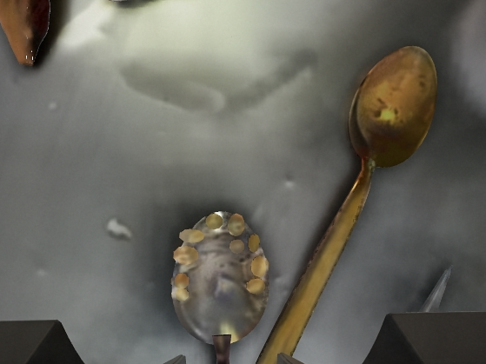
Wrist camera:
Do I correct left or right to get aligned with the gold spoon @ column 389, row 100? Right
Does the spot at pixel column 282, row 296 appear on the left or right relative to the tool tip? Right
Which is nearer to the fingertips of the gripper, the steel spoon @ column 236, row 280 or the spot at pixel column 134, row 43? The steel spoon @ column 236, row 280
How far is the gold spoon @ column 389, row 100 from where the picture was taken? 18 cm
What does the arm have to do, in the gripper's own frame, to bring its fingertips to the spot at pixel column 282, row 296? 3 cm to the right, 1 cm up, 3 cm forward
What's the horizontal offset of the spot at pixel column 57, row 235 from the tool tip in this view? 8 cm to the left
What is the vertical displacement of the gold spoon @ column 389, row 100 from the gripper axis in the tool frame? 10 cm up
